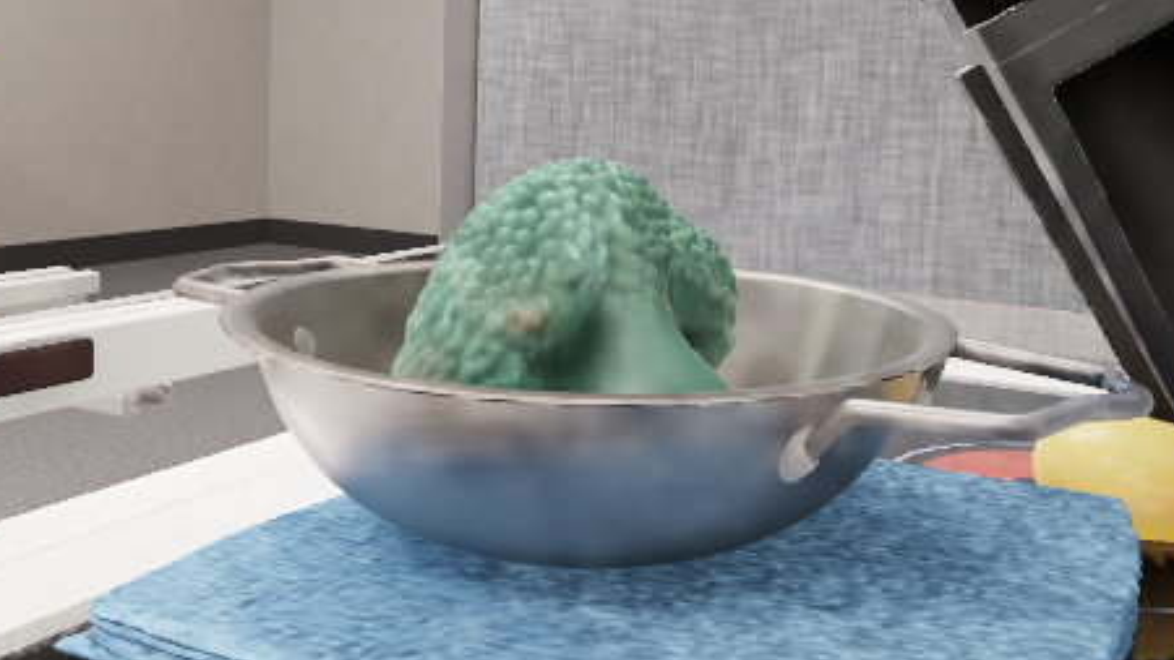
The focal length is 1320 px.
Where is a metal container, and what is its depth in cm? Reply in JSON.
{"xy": [851, 363], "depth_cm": 20.4}
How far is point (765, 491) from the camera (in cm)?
15.1
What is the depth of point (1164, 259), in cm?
17.8
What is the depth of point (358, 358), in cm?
20.2
